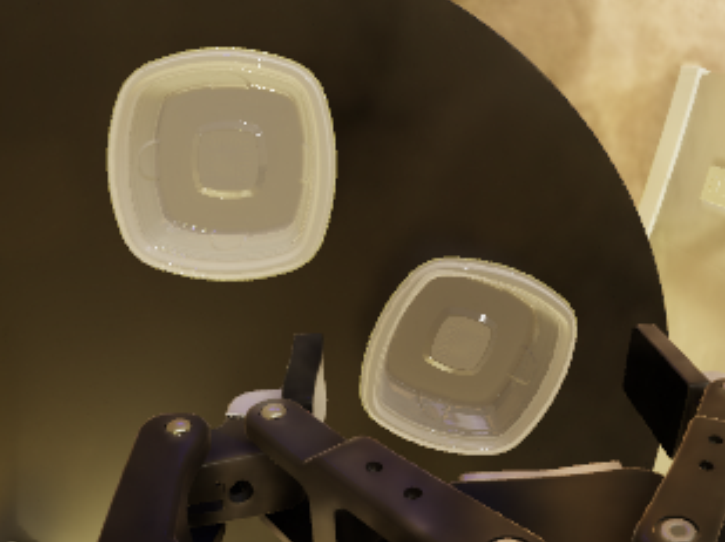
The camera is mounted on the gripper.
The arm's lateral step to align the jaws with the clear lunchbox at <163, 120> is 19.9 centimeters left.
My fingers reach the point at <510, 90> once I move 9.3 centimeters right, 6.8 centimeters up and 34.6 centimeters forward.
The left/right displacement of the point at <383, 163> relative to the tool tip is 1.5 centimeters left.
